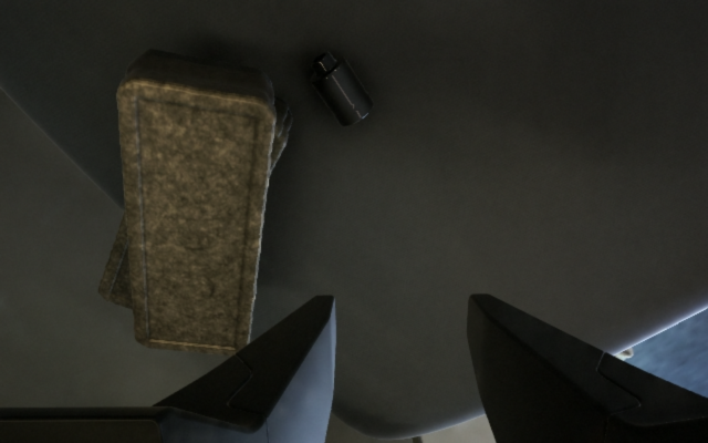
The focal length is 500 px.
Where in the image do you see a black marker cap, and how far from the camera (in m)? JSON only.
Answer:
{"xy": [342, 98], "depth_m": 0.208}

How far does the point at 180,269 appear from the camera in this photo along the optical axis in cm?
20.1

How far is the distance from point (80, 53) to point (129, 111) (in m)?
0.073

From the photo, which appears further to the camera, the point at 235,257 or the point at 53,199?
the point at 53,199

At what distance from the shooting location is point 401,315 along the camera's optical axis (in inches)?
11.64

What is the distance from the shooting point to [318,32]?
0.210m

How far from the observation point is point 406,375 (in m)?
0.321

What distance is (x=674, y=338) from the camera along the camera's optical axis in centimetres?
148.2

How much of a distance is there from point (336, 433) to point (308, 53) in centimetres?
31.9

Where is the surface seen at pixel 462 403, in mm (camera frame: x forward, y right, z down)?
(333, 73, 122)

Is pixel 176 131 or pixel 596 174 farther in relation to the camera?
pixel 596 174

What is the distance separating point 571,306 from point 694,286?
7.2 cm

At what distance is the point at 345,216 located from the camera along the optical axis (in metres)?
0.260

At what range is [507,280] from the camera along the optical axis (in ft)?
0.940

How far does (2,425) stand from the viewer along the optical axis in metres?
0.034

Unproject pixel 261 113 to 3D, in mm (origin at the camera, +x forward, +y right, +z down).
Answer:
(163, -30, -35)

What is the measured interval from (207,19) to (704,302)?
320 mm

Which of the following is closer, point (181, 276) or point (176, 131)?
point (176, 131)

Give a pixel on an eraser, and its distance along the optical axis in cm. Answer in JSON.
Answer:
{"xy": [198, 209], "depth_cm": 18.5}
